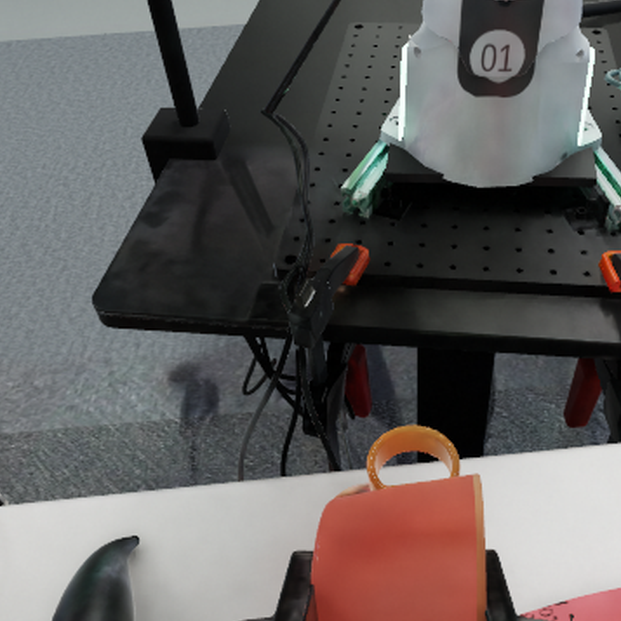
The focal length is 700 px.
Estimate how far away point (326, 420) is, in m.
0.55
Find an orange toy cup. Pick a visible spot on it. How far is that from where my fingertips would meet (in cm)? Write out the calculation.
Where the fingertips would meet: at (392, 582), depth ~ 18.2 cm
Orange toy cup: at (413, 587), depth ~ 15.5 cm
Ahead = object depth - fingertip depth = 15.5 - 18.2 = -2.7 cm
Right of the fingertips ~ 0.4 cm
Down from the fingertips ~ -0.7 cm
Distance = sqrt(ahead**2 + right**2 + down**2) = sqrt((-2.7)**2 + 0.4**2 + (-0.7)**2) = 2.8 cm
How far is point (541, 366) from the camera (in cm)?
147.8
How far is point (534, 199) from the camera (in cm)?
59.7
